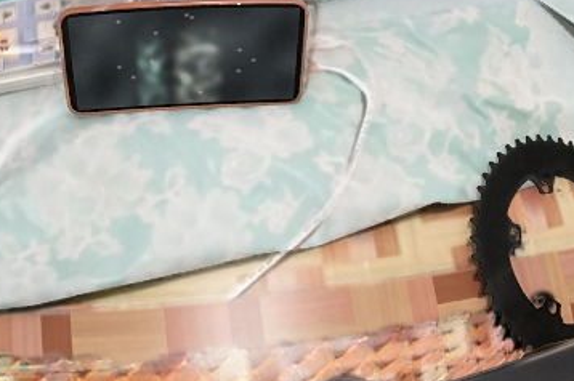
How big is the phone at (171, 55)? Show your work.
Physical size ~ 16.1 cm
Opposite edges: (60, 61), (305, 48)
Apparent size = sqrt((305 - 60)**2 + (61 - 48)**2) = 245 px
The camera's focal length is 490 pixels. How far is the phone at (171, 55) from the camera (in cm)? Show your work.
Depth = focal length * physical size / apparent size = 490 * 16.1 / 245 = 32.2 cm
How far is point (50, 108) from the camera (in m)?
0.317
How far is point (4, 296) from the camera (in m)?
0.262
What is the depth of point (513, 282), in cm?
30.1
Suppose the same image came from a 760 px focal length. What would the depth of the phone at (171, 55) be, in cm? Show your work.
Depth = focal length * physical size / apparent size = 760 * 16.1 / 245 = 49.9 cm
